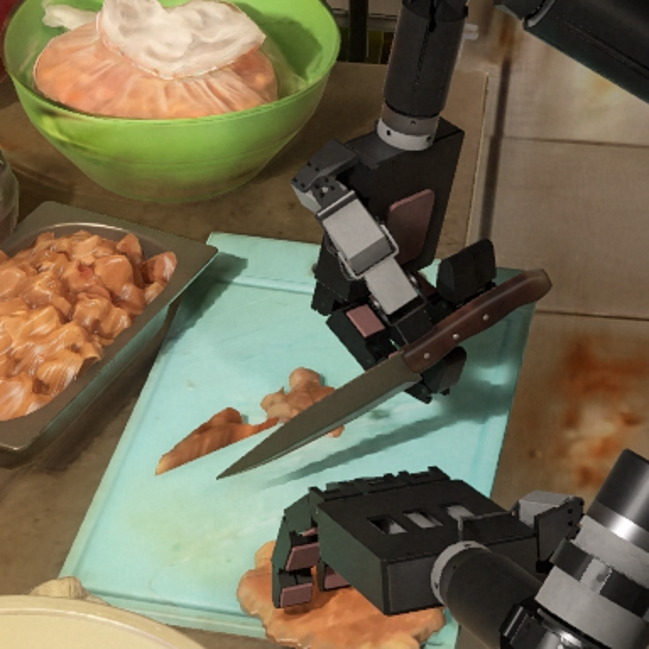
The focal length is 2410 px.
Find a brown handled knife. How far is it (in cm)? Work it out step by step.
Pixel: (529, 289)
Opposite edges: (241, 473), (547, 274)
Apparent span = sqrt((547 - 241)^2 + (473 - 274)^2) = 365 px
Real span ≈ 28.3 cm
Distance = focal length * real span / apparent span = 2410 * 28.3 / 365 = 186.9 cm
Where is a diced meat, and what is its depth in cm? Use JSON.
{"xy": [115, 279], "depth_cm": 203.0}
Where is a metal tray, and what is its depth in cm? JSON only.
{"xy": [2, 447], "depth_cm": 186.7}
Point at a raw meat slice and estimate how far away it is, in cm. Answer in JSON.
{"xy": [191, 447], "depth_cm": 193.6}
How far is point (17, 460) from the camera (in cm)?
193.7
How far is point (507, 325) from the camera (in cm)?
211.4
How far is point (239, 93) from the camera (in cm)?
220.8
